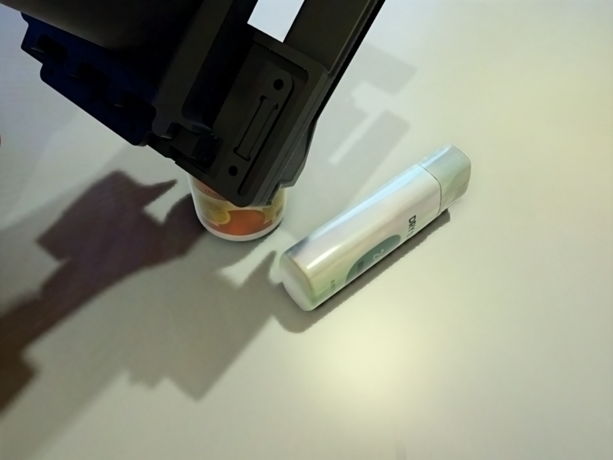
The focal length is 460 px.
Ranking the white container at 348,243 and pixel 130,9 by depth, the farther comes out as the white container at 348,243.
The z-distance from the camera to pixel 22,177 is 288 mm.
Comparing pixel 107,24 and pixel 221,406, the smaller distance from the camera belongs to pixel 107,24.
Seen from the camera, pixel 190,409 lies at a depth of 222 mm.
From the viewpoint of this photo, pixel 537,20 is 411 mm away.
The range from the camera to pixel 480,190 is 304 mm.
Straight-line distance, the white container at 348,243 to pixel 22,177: 211 mm.
